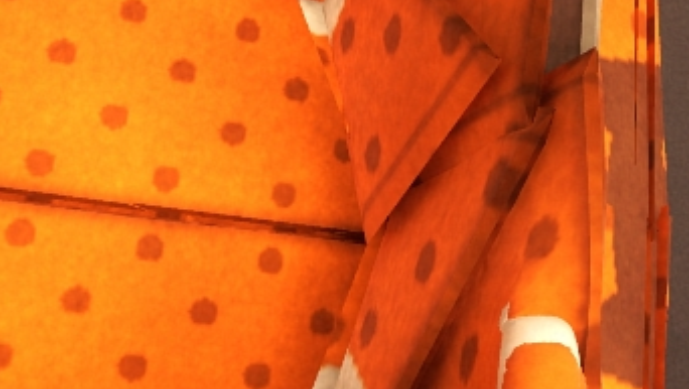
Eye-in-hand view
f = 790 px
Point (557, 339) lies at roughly 10 centimeters from the camera.
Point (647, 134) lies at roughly 21 centimeters from the camera.
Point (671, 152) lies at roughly 30 centimeters from the camera.
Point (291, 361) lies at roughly 25 centimeters from the camera.
